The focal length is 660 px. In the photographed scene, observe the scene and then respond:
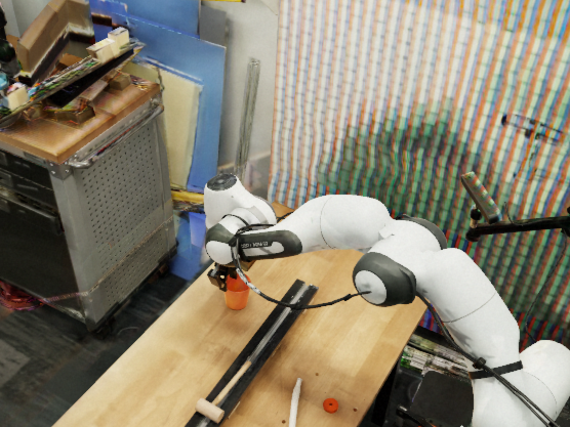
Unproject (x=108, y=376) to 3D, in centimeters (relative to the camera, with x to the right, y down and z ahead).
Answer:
(-43.8, 40.4, 163.5)

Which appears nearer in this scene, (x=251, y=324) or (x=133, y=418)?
(x=133, y=418)

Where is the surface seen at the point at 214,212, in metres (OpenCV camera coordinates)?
(-0.160, -0.002, 1.505)

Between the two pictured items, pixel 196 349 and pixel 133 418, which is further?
pixel 196 349

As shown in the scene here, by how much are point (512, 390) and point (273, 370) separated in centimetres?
70.0

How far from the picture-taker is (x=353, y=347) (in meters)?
1.73

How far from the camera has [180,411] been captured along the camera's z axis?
1569 millimetres

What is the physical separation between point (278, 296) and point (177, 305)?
0.28 meters

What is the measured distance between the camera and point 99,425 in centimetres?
153.2

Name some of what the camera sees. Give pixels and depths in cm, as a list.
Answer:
- wooden mallet (210,409): 148.0 cm
- long black slab (285,321): 171.6 cm

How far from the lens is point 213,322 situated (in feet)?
5.84

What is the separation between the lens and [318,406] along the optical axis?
1595mm

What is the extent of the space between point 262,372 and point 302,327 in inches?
7.13

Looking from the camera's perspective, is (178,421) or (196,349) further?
(196,349)

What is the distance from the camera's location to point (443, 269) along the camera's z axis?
3.774ft

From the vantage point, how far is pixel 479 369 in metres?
1.14

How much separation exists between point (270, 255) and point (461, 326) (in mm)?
409

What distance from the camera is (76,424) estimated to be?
5.025 feet
